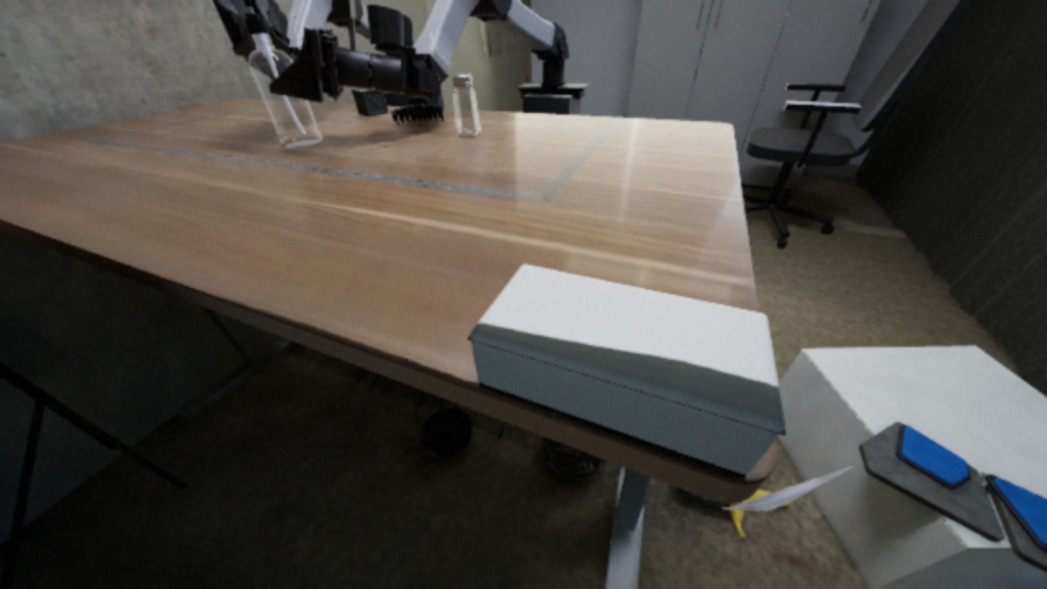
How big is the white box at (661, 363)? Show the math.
Real size ≈ 13.9 cm
Edge pixels: (491, 304), (781, 406)
Apparent size = √((781 − 491)² + (406 − 304)²) = 307 px
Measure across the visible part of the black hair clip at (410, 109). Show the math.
Real size ≈ 10.8 cm
Edge pixels: (391, 111), (441, 107)
Apparent size = √((441 − 391)² + (111 − 107)²) = 50 px
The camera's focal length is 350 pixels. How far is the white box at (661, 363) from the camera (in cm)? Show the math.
Depth = focal length × real size / apparent size = 350 × 13.9 / 307 = 15.8 cm
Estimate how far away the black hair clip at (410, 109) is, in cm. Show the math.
Depth = focal length × real size / apparent size = 350 × 10.8 / 50 = 75.6 cm
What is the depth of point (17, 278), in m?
0.835
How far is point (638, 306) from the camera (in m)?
0.188
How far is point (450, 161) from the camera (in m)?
0.547
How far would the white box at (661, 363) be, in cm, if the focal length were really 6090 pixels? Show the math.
Depth = focal length × real size / apparent size = 6090 × 13.9 / 307 = 275.7 cm
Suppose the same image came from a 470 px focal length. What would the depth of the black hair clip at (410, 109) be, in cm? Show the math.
Depth = focal length × real size / apparent size = 470 × 10.8 / 50 = 101.5 cm
